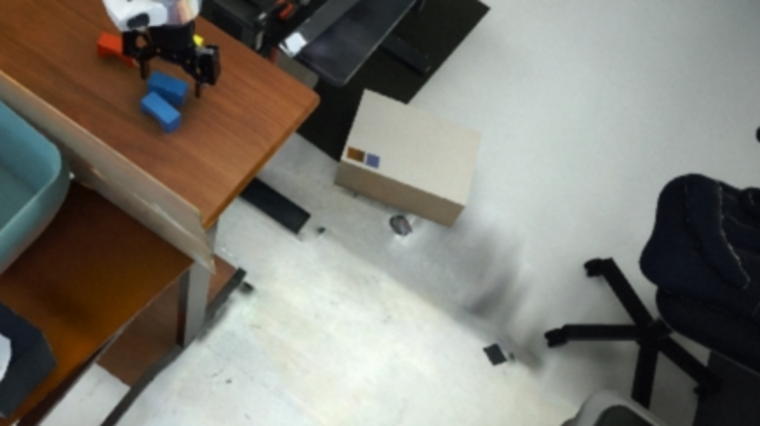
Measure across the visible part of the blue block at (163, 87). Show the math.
Real span ≈ 6.6 cm
Edge pixels: (148, 81), (187, 96)
Apparent span = √((187 − 148)² + (96 − 81)²) = 42 px
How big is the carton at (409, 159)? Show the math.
Real span ≈ 38.2 cm
Edge pixels: (348, 136), (471, 182)
Apparent span = √((471 − 348)² + (182 − 136)²) = 131 px
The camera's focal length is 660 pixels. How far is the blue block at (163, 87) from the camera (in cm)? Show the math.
Distance = focal length × real span ÷ apparent span = 660 × 6.6 ÷ 42 = 103.7 cm
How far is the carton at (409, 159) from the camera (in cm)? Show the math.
Distance = focal length × real span ÷ apparent span = 660 × 38.2 ÷ 131 = 192.5 cm
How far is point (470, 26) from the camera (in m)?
2.379
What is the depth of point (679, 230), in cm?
148.9
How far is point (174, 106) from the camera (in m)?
1.086
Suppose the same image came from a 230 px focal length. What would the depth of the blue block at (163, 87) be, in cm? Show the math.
Distance = focal length × real span ÷ apparent span = 230 × 6.6 ÷ 42 = 36.1 cm
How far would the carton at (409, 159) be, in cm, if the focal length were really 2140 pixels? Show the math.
Distance = focal length × real span ÷ apparent span = 2140 × 38.2 ÷ 131 = 624.0 cm
